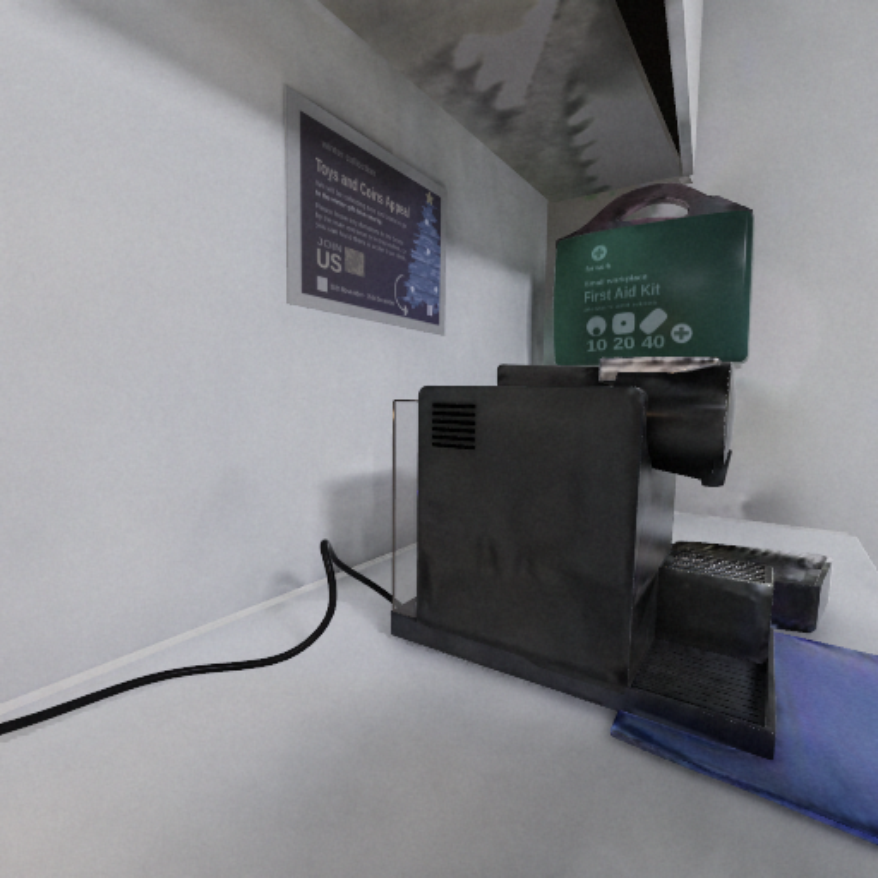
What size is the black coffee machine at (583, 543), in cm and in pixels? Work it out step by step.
True size ~ 25.8 cm
Endpoints: (583, 365), (583, 699)
Size in pixels = 699 - 365 = 334 px
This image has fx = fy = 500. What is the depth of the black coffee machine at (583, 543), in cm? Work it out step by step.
Depth = focal length * true size / size in pixels = 500 * 25.8 / 334 = 38.6 cm
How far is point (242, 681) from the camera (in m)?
0.403
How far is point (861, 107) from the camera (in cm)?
83.5
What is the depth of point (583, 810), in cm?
28.1
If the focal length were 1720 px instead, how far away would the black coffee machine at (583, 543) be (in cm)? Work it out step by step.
Depth = focal length * true size / size in pixels = 1720 * 25.8 / 334 = 132.9 cm
